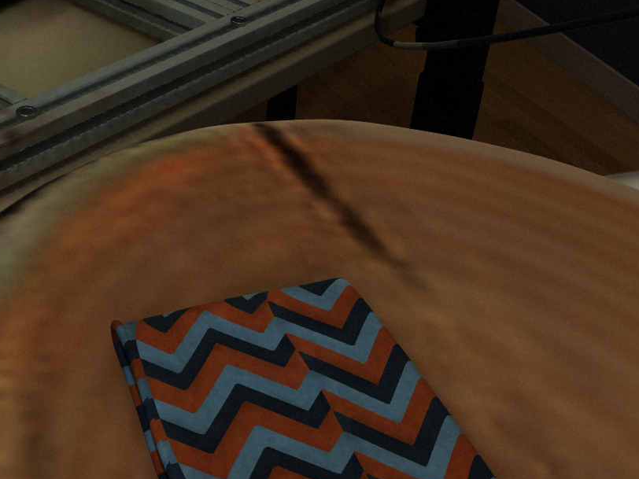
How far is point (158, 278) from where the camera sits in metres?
0.298

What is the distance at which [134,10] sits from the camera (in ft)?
2.017

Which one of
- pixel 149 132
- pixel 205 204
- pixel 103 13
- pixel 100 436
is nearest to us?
pixel 100 436

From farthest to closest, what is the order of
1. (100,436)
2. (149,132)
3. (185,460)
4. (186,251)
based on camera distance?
1. (149,132)
2. (186,251)
3. (100,436)
4. (185,460)

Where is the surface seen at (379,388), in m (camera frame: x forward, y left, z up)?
(0.255, -0.017, -0.042)

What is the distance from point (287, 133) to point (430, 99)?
3.578 feet

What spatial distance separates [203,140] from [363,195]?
71 mm

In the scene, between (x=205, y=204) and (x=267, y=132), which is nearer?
(x=205, y=204)

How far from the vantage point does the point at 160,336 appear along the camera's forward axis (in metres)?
0.258

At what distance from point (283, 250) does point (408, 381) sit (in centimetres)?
7.5

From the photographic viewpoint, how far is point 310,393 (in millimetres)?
250

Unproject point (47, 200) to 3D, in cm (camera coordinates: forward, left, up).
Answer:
(33.4, 9.8, 1.4)

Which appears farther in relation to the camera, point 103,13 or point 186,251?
point 103,13

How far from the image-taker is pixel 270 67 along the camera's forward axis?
59.4 centimetres

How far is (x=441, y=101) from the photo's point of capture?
4.688 ft

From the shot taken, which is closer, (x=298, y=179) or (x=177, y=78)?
(x=298, y=179)

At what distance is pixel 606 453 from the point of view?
0.265 meters

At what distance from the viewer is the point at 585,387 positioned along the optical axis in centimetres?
28.4

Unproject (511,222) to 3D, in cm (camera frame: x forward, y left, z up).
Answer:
(34.8, -7.2, 0.7)

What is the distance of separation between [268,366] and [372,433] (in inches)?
1.36

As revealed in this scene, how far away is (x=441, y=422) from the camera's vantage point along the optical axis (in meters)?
0.250

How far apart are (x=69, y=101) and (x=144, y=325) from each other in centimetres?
26.0

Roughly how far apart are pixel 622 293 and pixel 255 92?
1.040 ft
